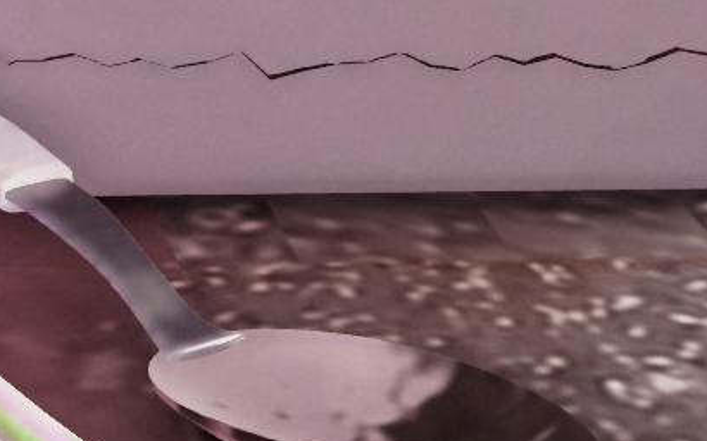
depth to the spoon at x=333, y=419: 33.0 cm.
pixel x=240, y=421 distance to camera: 32.4 cm.
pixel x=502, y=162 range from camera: 38.8 cm.
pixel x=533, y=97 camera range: 38.3 cm.
